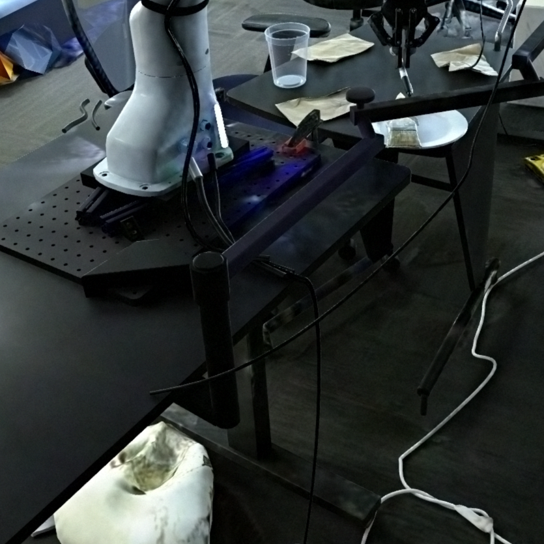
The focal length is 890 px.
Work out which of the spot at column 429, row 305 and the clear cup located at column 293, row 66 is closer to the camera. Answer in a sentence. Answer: Looking at the spot at column 429, row 305 and the clear cup located at column 293, row 66, the camera sits closer to the clear cup located at column 293, row 66.
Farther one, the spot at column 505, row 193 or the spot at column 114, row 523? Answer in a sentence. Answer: Of the spot at column 505, row 193 and the spot at column 114, row 523, the more remote from the camera is the spot at column 505, row 193.
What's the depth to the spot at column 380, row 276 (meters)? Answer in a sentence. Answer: From the lens, the spot at column 380, row 276 is about 2.48 m away.
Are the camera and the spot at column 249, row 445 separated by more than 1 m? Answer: Yes.
